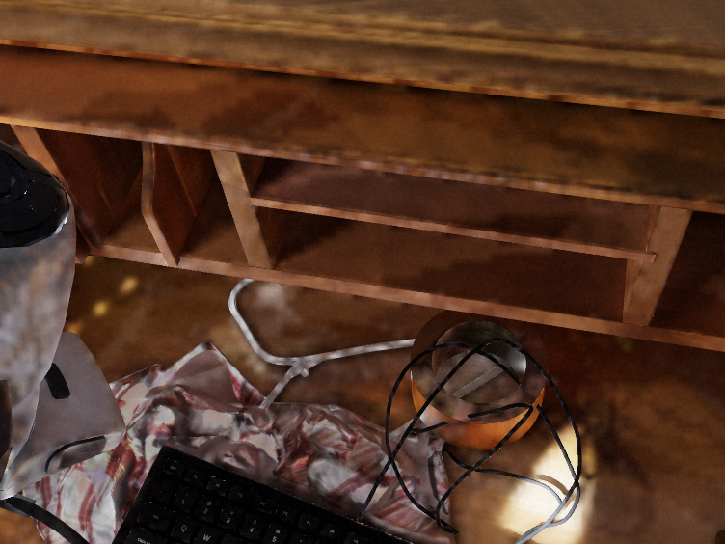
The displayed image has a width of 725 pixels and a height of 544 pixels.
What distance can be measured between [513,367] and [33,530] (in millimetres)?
419

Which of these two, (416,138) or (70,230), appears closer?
(70,230)

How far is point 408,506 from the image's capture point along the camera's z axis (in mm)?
661

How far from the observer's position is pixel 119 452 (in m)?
0.686

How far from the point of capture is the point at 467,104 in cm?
39.6

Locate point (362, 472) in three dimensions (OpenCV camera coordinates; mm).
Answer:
(1, 156, 649)

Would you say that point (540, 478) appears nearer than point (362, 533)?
No

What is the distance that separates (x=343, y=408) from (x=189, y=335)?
0.552 feet

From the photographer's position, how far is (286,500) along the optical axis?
2.073 ft

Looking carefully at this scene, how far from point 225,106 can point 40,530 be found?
1.383 feet

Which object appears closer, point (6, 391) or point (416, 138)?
point (6, 391)

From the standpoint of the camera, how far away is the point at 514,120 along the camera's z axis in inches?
15.32

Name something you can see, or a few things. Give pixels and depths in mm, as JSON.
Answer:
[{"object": "white hanger", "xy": [294, 369], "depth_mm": 742}, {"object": "black cable", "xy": [390, 459], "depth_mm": 624}]

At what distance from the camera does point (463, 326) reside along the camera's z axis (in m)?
0.699

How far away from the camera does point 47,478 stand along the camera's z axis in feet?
2.325

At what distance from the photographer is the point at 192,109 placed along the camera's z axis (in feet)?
1.378

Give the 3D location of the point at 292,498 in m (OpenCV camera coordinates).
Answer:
(-0.053, 0.171, 0.632)

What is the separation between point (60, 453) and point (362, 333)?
1.324ft
